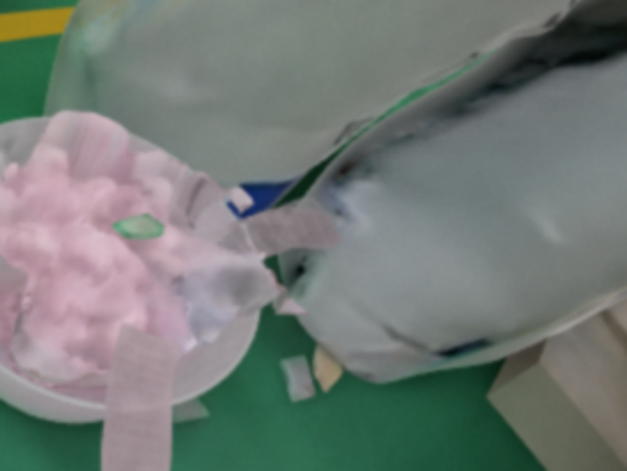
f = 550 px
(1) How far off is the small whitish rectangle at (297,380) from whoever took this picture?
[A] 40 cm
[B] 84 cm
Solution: A
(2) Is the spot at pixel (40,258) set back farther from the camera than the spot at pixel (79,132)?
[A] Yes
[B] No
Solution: B
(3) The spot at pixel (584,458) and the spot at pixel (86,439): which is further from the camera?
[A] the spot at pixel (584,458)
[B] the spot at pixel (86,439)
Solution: A
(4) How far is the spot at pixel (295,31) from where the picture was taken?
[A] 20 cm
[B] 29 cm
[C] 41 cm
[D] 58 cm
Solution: B
